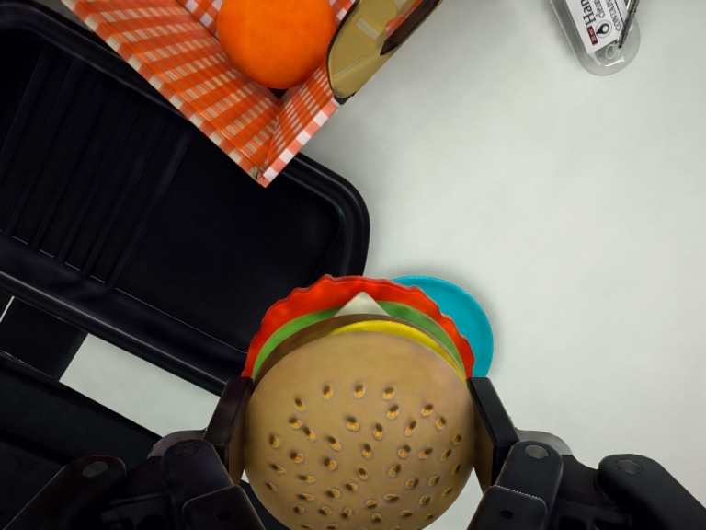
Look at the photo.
Pick the nearer of the hamburger toy near (329, 434) and the spot at (156, 205). Reply in plain English.

Looking at the hamburger toy near (329, 434) and the spot at (156, 205), the camera sits closer to the hamburger toy near (329, 434).

Pick the nearer of the spot at (464, 397) and the spot at (662, 64). Reply in plain English.

Looking at the spot at (464, 397) and the spot at (662, 64), the camera sits closer to the spot at (464, 397).

Pick the nearer of the spot at (149, 501) and the spot at (188, 525). Reply in plain English.

Looking at the spot at (149, 501) and the spot at (188, 525), the camera sits closer to the spot at (188, 525).

Estimate the real-world distance between the hamburger toy near (329, 434) and the spot at (418, 187). Reply in plain English.

Going straight from the hamburger toy near (329, 434) to the spot at (418, 187) covers 22.1 centimetres.

